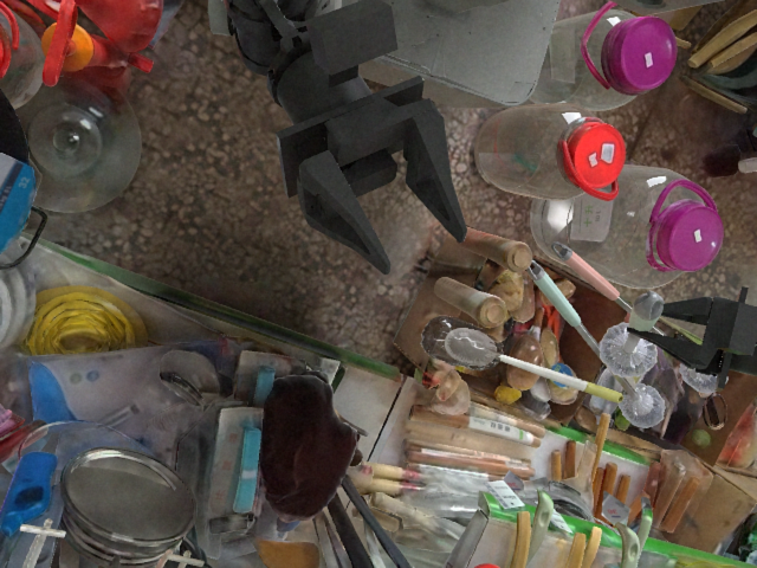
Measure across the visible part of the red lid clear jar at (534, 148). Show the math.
Actual size ≈ 17.2 cm
Edge pixels: (522, 195), (547, 104)
Size in pixels = √((547 − 522)² + (195 − 104)²) = 94 px
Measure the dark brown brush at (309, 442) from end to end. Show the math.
Actual size ≈ 21.7 cm
Edge pixels: (304, 371), (315, 516)
Size in pixels = √((315 − 304)² + (516 − 371)²) = 145 px
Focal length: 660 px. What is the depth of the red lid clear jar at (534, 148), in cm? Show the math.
Depth = focal length × actual size ÷ size in pixels = 660 × 17.2 ÷ 94 = 120.8 cm
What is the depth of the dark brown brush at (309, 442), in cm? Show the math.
Depth = focal length × actual size ÷ size in pixels = 660 × 21.7 ÷ 145 = 98.8 cm
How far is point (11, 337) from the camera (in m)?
0.910
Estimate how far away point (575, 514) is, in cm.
130.4
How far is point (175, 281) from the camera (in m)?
1.209
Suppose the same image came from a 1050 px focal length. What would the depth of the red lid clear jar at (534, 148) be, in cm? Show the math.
Depth = focal length × actual size ÷ size in pixels = 1050 × 17.2 ÷ 94 = 192.1 cm
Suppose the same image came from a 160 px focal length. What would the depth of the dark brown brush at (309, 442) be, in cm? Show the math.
Depth = focal length × actual size ÷ size in pixels = 160 × 21.7 ÷ 145 = 23.9 cm
